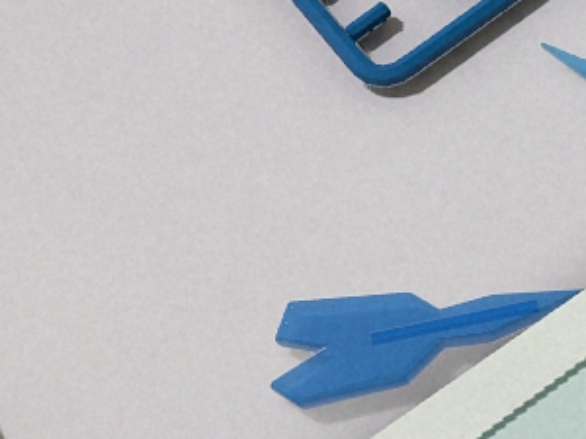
The camera is separated from point column 53, row 24 by 24.5 centimeters.
From the lens, point column 22, row 69 is about 24.3 centimeters away.
A straight line from point column 36, row 18 to point column 22, row 69 would be 0.9 centimeters long.
